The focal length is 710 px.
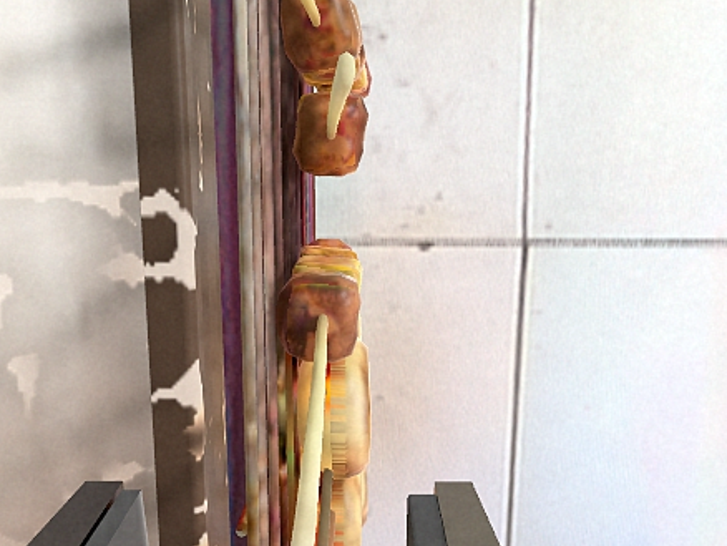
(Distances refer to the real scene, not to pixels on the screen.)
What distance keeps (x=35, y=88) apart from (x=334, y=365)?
112mm

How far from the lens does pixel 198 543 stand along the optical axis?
14.9 centimetres

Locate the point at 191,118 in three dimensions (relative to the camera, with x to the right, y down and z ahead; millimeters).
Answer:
(-34, -31, 142)

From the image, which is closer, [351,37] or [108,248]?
[108,248]

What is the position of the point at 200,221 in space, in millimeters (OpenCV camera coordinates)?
(-34, -11, 148)

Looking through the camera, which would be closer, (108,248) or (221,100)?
(108,248)

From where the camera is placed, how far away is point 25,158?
0.395ft

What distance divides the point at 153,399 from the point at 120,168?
47 millimetres

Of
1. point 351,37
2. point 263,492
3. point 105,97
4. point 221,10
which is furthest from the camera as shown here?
point 221,10

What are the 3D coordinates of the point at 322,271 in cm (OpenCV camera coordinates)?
(-1.1, 0.0, 18.9)

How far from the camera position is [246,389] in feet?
0.49

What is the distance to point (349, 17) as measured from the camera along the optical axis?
19.6 cm

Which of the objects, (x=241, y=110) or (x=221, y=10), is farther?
(x=221, y=10)

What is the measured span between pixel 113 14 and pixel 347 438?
0.12 m

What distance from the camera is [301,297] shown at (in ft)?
0.56

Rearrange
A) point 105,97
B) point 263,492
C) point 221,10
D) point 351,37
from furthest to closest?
point 221,10 > point 351,37 > point 263,492 > point 105,97

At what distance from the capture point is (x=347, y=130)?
0.652 feet

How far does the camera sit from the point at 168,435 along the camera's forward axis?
0.15 meters

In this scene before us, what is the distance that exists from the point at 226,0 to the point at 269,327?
0.23m

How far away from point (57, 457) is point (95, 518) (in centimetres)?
6.8

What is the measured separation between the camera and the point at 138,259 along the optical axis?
139 mm

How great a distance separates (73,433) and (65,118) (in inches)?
2.25

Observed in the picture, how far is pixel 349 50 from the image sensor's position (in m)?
0.20
